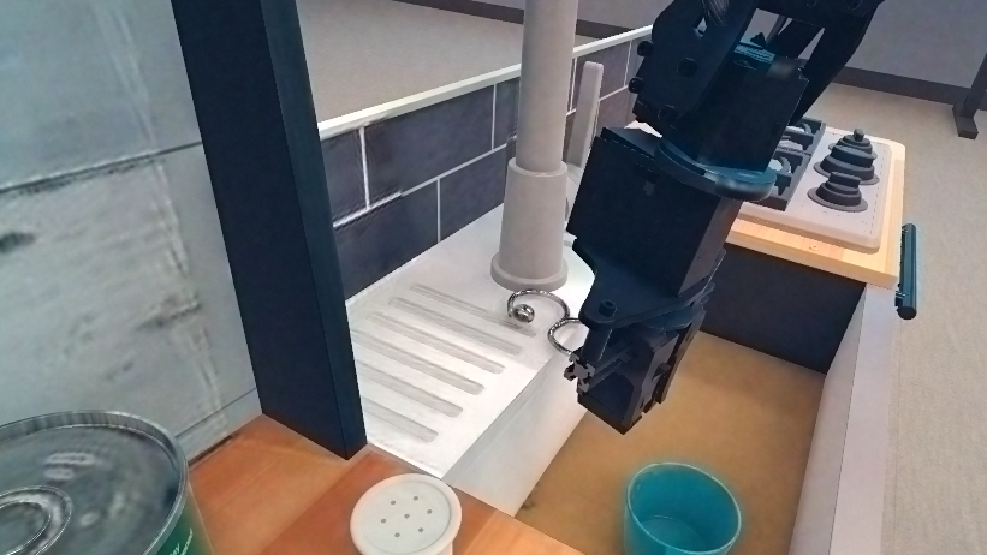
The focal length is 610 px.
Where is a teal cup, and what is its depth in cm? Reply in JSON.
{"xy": [703, 527], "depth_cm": 34.3}
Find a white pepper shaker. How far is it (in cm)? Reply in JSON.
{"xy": [409, 505], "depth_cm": 17.2}
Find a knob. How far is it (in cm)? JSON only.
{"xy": [848, 160], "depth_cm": 55.7}
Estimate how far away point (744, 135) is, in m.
0.18
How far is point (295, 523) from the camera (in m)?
0.22
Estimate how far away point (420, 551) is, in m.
0.16
